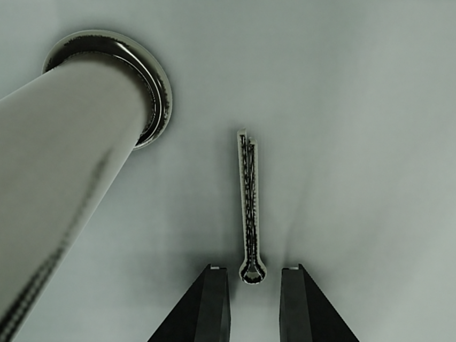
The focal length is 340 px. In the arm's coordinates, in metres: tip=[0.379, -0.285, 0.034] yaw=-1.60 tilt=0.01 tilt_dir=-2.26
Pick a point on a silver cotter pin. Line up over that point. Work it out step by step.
Silver cotter pin: at (251, 277)
Going straight down, the gripper lands at: (254, 281)
Gap right in the image ≈ -0.001 m
Gap up in the image ≈ 0.005 m
Image right, in the arm's axes = (cos(yaw), sin(yaw)) = (cos(-1.60), sin(-1.60)) = (-0.029, -1.000)
Image up, in the arm's axes = (-sin(yaw), cos(yaw)) = (1.000, -0.029)
Move = gap right × image right + gap up × image up = -0.001 × (-0.029, -1.000) + 0.005 × (1.000, -0.029) = (0.005, 0.001) m
Goal = tip + move = (0.379, -0.285) + (0.005, 0.001) = (0.384, -0.284) m
Length of the move = √(0.005² + 0.001²) = 0.005 m
Lined up already (within 0.02 m)? 0.005 < 0.02, so yes
